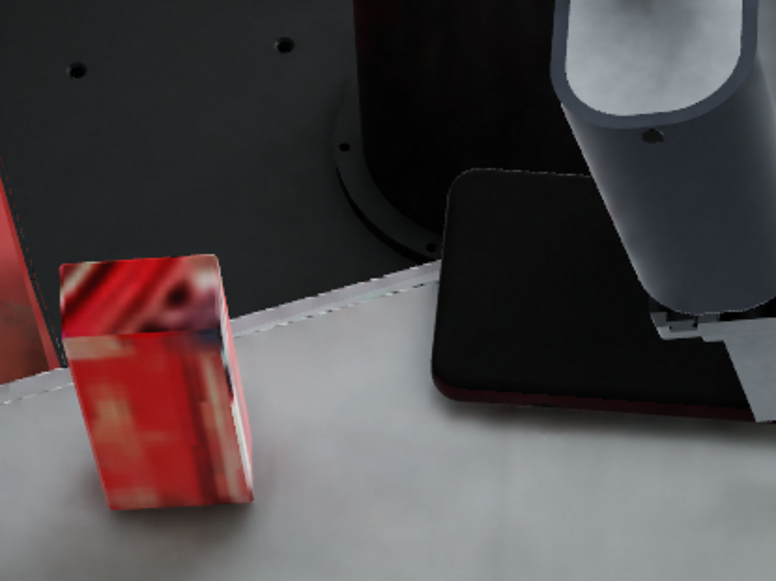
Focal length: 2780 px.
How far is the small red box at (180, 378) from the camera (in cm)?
75.5
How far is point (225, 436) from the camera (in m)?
0.763
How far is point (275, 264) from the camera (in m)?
1.651
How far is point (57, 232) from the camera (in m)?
1.657
